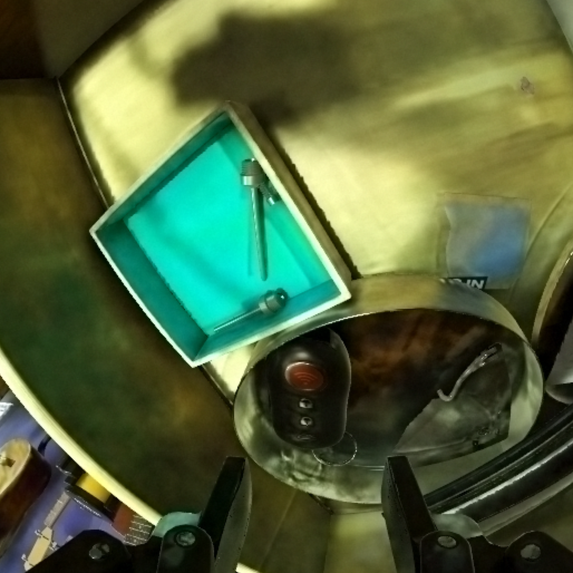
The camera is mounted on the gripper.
the point at (183, 360) left-right offset relative to the gripper (centimetres) ... 6 to the left
the car key fob at pixel (299, 399) alignment move from the gripper's centerline (centimetres) ... 1 to the left / 2 up
alignment offset from the gripper's centerline to the dark curved strip at pixel (542, 481) (centimetres) ... 11 to the right / 4 down
wrist image vertical delta from the gripper axis to the blue paper note at pixel (491, 251) (centimetres) ... 7 up
fingertips to the point at (374, 455) (centimetres) ... 8
planar TCP move to the point at (109, 144) (centimetres) ... 8 to the left / 12 up
